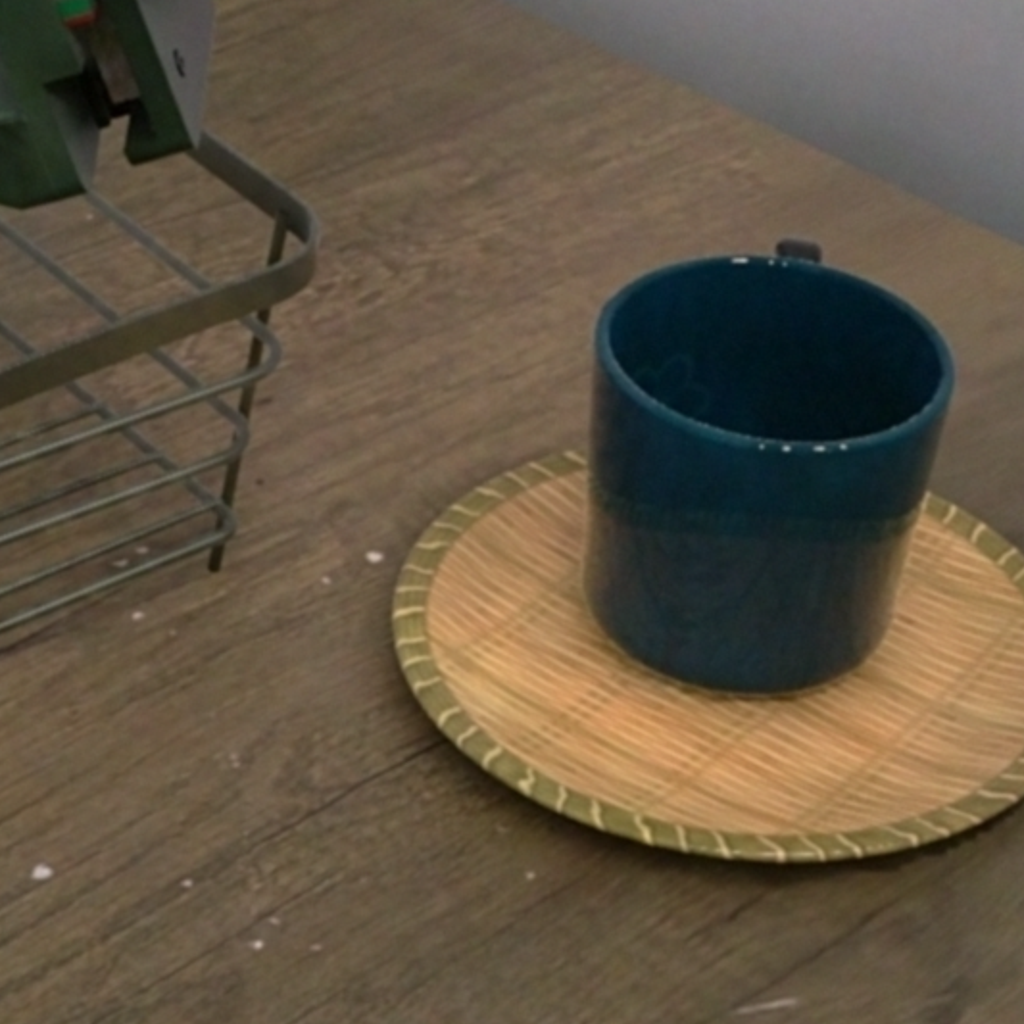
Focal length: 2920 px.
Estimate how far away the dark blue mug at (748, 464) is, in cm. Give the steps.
Real span ≈ 8.7 cm
Edges: (586, 455), (931, 475)
Apparent span = sqrt((931 - 586)^2 + (475 - 455)^2) = 346 px
Depth = focal length * real span / apparent span = 2920 * 8.7 / 346 = 73.4 cm
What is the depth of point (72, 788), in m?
0.73
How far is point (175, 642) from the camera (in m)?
0.78
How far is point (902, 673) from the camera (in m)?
0.77
